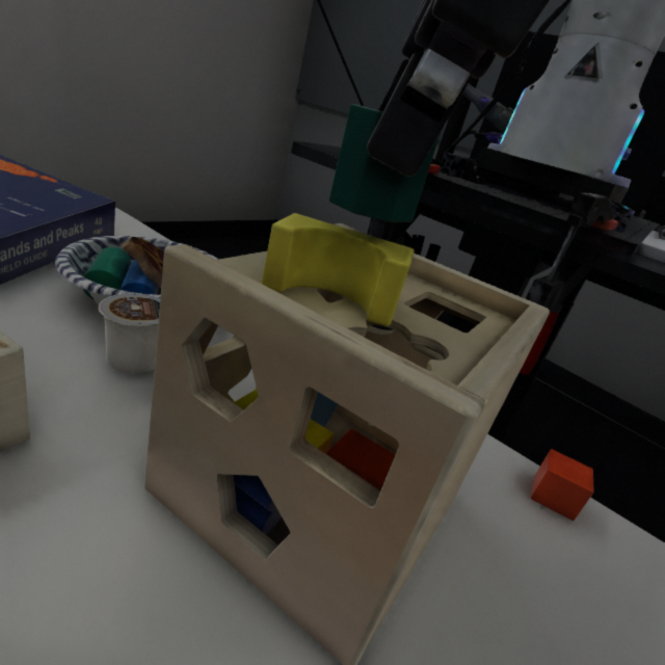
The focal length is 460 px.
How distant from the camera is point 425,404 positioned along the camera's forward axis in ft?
0.462

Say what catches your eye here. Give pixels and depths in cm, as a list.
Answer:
- red block (564, 484): 30.6 cm
- wooden shape sorter box (422, 416): 14.2 cm
- yellow block (354, 256): 20.7 cm

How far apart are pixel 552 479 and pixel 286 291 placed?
0.231 metres

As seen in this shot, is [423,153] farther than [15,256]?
No

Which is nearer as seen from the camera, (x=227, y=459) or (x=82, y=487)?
(x=227, y=459)

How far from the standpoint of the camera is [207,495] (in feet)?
0.717

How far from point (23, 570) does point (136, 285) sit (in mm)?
238

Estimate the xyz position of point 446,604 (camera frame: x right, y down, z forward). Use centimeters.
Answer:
(5.9, 14.0, 23.4)

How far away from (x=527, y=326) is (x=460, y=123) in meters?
0.785

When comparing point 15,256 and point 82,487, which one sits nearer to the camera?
point 82,487

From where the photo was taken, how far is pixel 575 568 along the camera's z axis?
276 mm

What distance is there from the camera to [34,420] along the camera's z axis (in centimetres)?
27.5

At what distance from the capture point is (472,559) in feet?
0.864

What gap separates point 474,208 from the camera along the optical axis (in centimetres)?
49.4

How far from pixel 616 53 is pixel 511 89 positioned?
1.459ft

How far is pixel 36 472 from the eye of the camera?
0.244 meters

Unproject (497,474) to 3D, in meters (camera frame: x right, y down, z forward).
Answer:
(0.122, 0.105, 0.337)

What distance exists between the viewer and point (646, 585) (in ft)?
0.913
